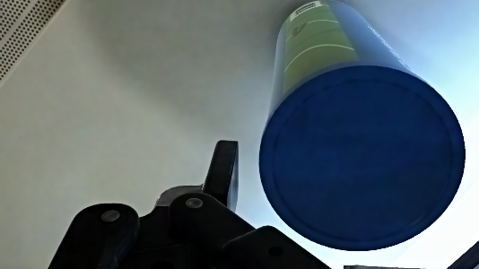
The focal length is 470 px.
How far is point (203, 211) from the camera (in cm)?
10.9
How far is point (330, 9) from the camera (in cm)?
29.7
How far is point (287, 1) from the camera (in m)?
0.361
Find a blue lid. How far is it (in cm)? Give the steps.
Pixel: (378, 170)
Edge pixels: (259, 155), (465, 155)
Size in pixels = 465 - 259 = 206 px
Real size ~ 7.5 cm
Depth = focal length * real size / size in pixels = 470 * 7.5 / 206 = 17.1 cm
